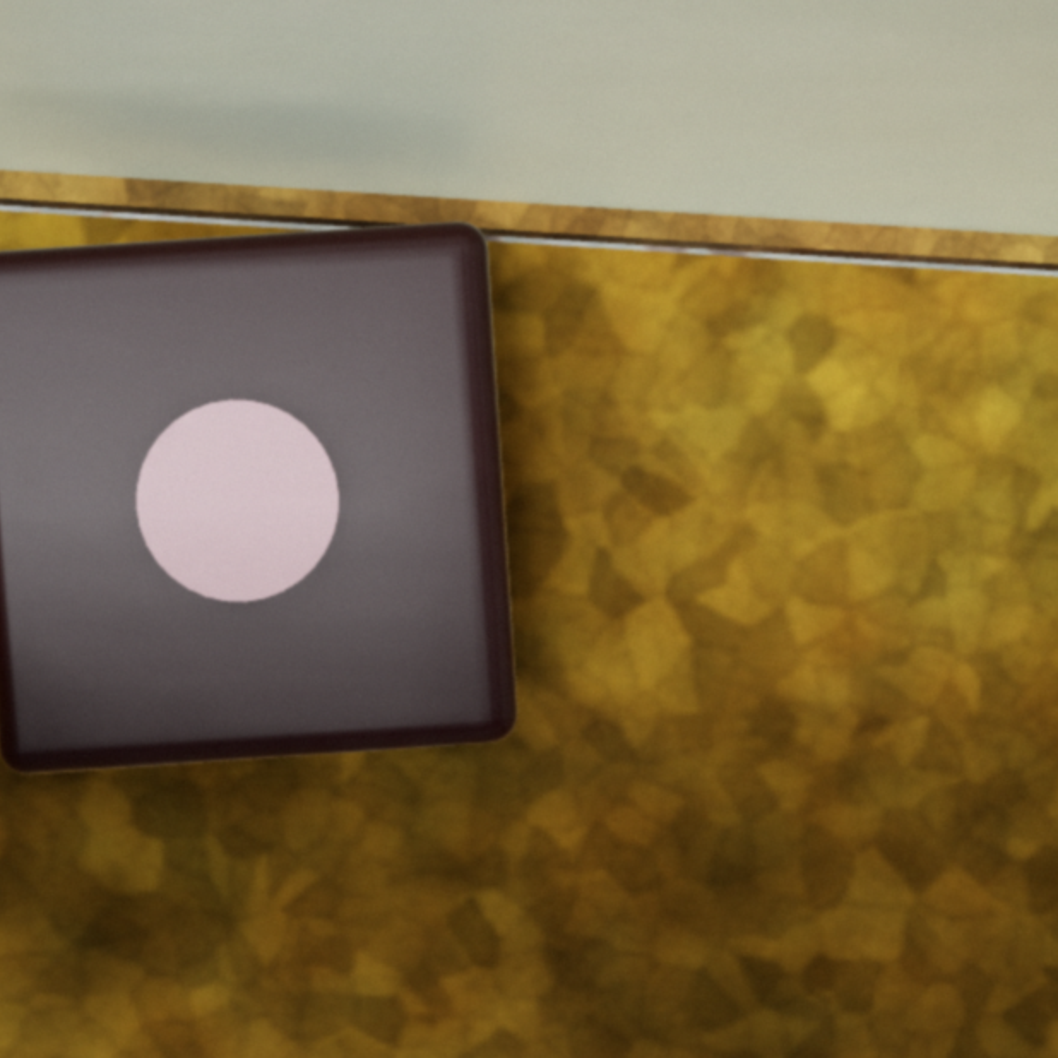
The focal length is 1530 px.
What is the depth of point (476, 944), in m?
0.14
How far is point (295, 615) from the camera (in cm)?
10.4
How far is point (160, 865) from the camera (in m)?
0.14
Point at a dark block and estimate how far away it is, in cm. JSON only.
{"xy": [156, 596], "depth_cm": 10.4}
